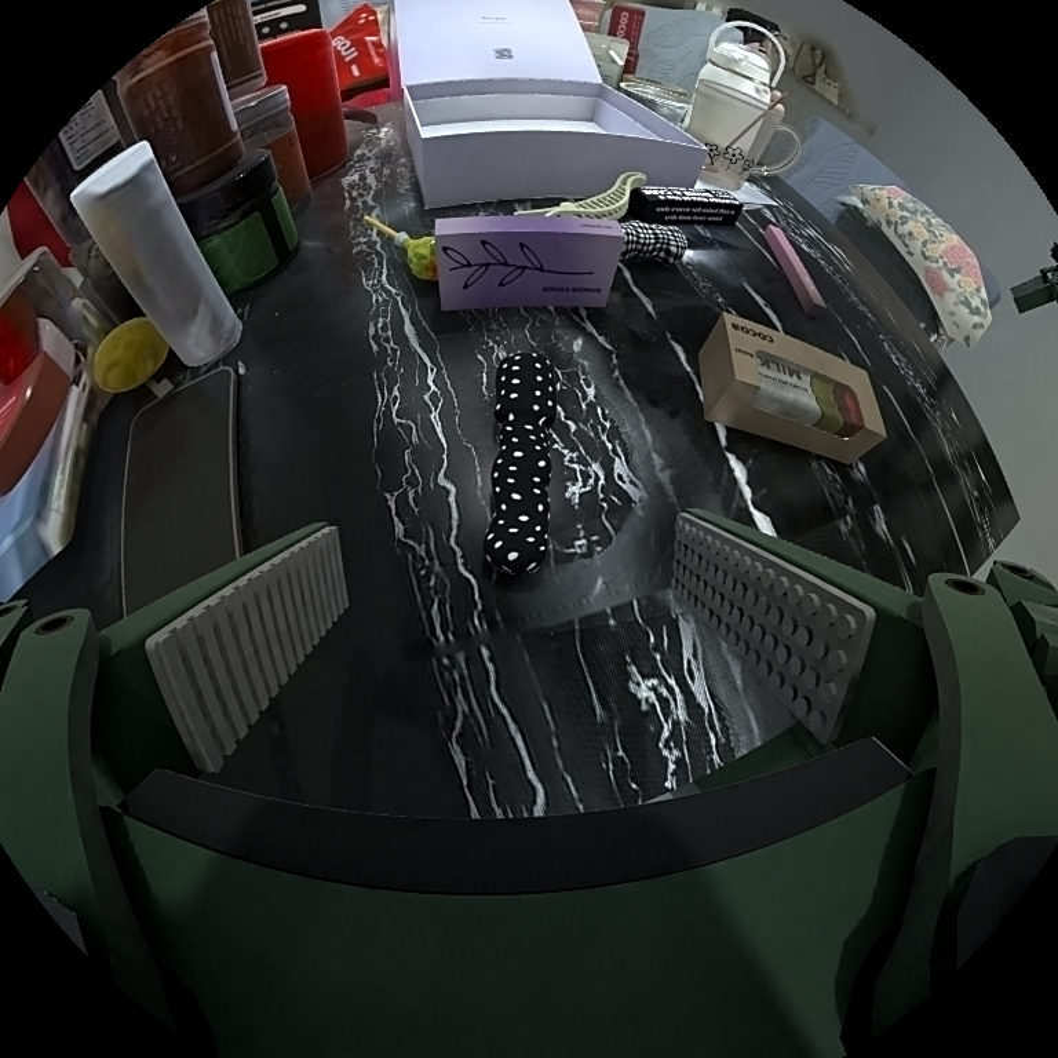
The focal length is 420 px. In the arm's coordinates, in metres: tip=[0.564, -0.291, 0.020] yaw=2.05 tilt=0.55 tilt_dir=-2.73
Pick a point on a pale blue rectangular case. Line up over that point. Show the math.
Pale blue rectangular case: pixel (55, 471)
Where the gripper would land: (503, 578)
Gap right in the picture ≈ -0.242 m
Gap up in the picture ≈ 0.046 m
Picture right, in the arm's axes = (cos(yaw), sin(yaw)) = (cos(2.05), sin(2.05)) = (-0.461, 0.887)
Picture up, in the arm's axes = (-sin(yaw), cos(yaw)) = (-0.887, -0.461)
Move = gap right × picture right + gap up × picture up = -0.242 × (-0.461, 0.887) + 0.046 × (-0.887, -0.461) = (0.071, -0.236) m
Goal = tip + move = (0.564, -0.291) + (0.071, -0.236) = (0.635, -0.527) m
Distance to move = √(0.071² + (-0.236)²) = 0.246 m
Already lined up (within 0.02 m)? 0.246 ≥ 0.02, so no
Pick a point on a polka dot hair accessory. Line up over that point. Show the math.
Polka dot hair accessory: pixel (525, 493)
Where the gripper would land: (503, 578)
Gap right in the picture ≈ 0.008 m
Gap up in the picture ≈ 0.027 m
Picture right, in the arm's axes = (cos(yaw), sin(yaw)) = (cos(2.05), sin(2.05)) = (-0.461, 0.887)
Picture up, in the arm's axes = (-sin(yaw), cos(yaw)) = (-0.887, -0.461)
Move = gap right × picture right + gap up × picture up = 0.008 × (-0.461, 0.887) + 0.027 × (-0.887, -0.461) = (-0.028, -0.005) m
Goal = tip + move = (0.564, -0.291) + (-0.028, -0.005) = (0.536, -0.296) m
Distance to move = √((-0.028)² + (-0.005)²) = 0.028 m
Already lined up (within 0.02 m)? 0.028 ≥ 0.02, so no
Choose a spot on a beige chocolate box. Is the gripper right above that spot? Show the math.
Beige chocolate box: pixel (820, 397)
Where the gripper would land: (503, 578)
Gap right in the picture ≈ 0.152 m
Gap up in the picture ≈ 0.072 m
Picture right, in the arm's axes = (cos(yaw), sin(yaw)) = (cos(2.05), sin(2.05)) = (-0.461, 0.887)
Picture up, in the arm's axes = (-sin(yaw), cos(yaw)) = (-0.887, -0.461)
Move = gap right × picture right + gap up × picture up = 0.152 × (-0.461, 0.887) + 0.072 × (-0.887, -0.461) = (-0.134, 0.102) m
Goal = tip + move = (0.564, -0.291) + (-0.134, 0.102) = (0.430, -0.189) m
Distance to move = √((-0.134)² + 0.102²) = 0.168 m
Lined up (within 0.02 m)? 0.168 ≥ 0.02, so no
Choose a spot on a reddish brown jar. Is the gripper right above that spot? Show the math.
Reddish brown jar: pixel (212, 170)
Where the gripper would land: (503, 578)
Gap right in the picture ≈ -0.168 m
Gap up in the picture ≈ 0.211 m
Picture right, in the arm's axes = (cos(yaw), sin(yaw)) = (cos(2.05), sin(2.05)) = (-0.461, 0.887)
Picture up, in the arm's axes = (-sin(yaw), cos(yaw)) = (-0.887, -0.461)
Move = gap right × picture right + gap up × picture up = -0.168 × (-0.461, 0.887) + 0.211 × (-0.887, -0.461) = (-0.110, -0.246) m
Goal = tip + move = (0.564, -0.291) + (-0.110, -0.246) = (0.454, -0.537) m
Distance to move = √((-0.110)² + (-0.246)²) = 0.269 m
Lined up (within 0.02 m)? 0.269 ≥ 0.02, so no
